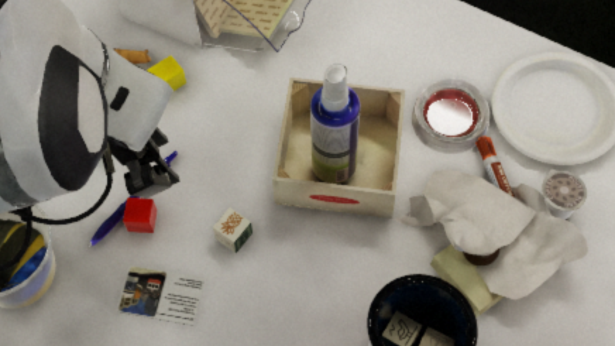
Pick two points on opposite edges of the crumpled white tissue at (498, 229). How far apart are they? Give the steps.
True size: about 16.6 cm
Opposite edges: (430, 178), (555, 271)
Size in the image = sqrt((555 - 430)^2 + (271 - 178)^2) = 156 px
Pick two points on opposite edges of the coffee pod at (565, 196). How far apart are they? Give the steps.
True size: about 4.8 cm
Opposite edges: (543, 180), (581, 207)
Size in the image = sqrt((581 - 543)^2 + (207 - 180)^2) = 47 px
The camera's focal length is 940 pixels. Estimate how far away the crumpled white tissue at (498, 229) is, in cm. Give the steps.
Depth = focal length * true size / size in the image = 940 * 16.6 / 156 = 100.0 cm
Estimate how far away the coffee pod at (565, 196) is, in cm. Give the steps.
Depth = focal length * true size / size in the image = 940 * 4.8 / 47 = 96.0 cm
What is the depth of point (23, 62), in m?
0.676
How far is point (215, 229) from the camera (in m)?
1.016
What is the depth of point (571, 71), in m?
1.126
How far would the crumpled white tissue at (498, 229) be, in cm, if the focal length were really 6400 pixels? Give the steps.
Depth = focal length * true size / size in the image = 6400 * 16.6 / 156 = 681.0 cm
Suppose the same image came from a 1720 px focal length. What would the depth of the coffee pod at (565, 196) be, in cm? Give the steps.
Depth = focal length * true size / size in the image = 1720 * 4.8 / 47 = 175.7 cm
